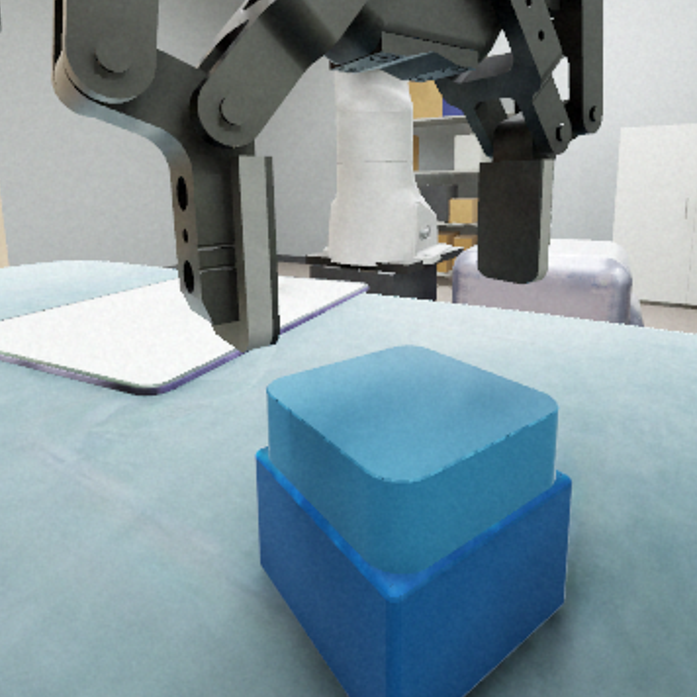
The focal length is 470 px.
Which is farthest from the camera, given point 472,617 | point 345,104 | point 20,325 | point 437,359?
point 345,104

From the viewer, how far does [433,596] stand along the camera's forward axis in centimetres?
10.7

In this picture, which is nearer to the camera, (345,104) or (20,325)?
(20,325)

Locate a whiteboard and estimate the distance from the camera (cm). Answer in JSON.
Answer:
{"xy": [167, 337], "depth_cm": 35.2}

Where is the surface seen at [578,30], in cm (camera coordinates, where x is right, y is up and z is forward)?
(6.8, 9.4, 12.2)

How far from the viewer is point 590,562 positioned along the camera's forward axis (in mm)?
160

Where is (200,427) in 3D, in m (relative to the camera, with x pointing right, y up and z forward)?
(-0.071, -0.033, 0.240)

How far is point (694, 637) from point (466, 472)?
85 mm

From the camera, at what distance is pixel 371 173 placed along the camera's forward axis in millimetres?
603

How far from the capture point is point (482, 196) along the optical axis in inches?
5.76

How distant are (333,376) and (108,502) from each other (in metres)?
0.107

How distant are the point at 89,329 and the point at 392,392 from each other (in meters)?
0.323

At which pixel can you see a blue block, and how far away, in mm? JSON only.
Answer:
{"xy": [406, 553], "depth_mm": 102}

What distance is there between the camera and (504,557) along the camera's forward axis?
0.120m

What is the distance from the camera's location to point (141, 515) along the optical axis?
18.2cm

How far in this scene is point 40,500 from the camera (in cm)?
19.1

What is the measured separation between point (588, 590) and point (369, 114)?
57.3 centimetres

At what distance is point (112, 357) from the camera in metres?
0.316
